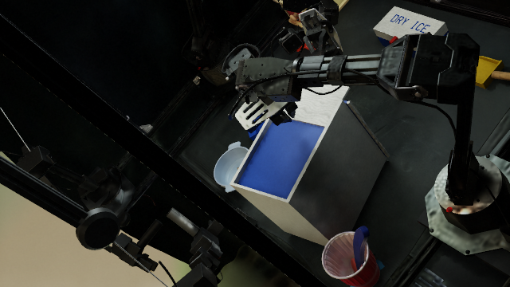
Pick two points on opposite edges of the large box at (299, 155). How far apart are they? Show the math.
Physical span ≈ 28.0 cm
Endpoints: (259, 132), (368, 195)
Span in pixels = √((368 - 259)² + (195 - 132)²) = 126 px
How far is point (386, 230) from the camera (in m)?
1.266
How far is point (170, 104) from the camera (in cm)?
193.9
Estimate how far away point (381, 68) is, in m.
0.861
